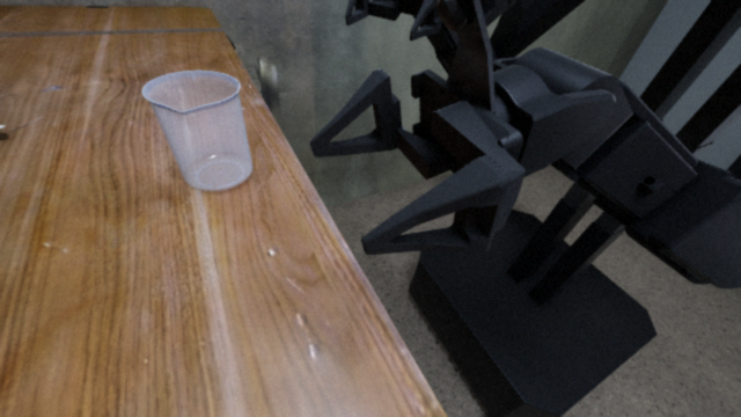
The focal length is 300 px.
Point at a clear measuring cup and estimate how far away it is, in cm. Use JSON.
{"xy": [204, 123], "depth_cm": 24.8}
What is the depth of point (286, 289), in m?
0.234
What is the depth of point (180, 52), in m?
0.564
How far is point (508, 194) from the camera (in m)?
0.150
